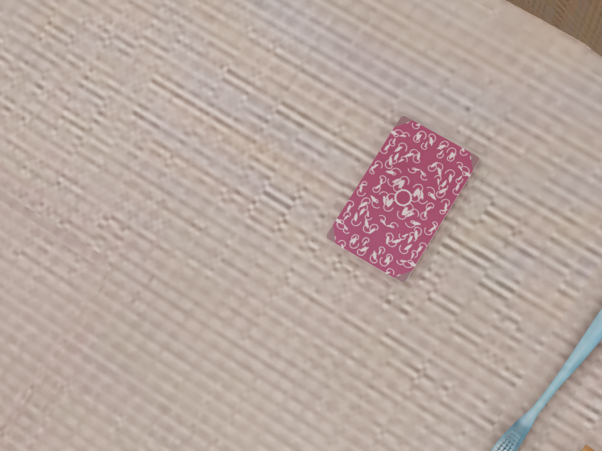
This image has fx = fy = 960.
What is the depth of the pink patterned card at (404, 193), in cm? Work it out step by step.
Actual size ≈ 9.5 cm
Edges: (364, 261), (440, 135)
Apparent size = sqrt((440 - 364)^2 + (261 - 135)^2) = 147 px
Depth = focal length * actual size / apparent size = 960 * 9.5 / 147 = 62.0 cm
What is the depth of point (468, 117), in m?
0.620
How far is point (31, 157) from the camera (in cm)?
63.0
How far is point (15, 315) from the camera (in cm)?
60.9
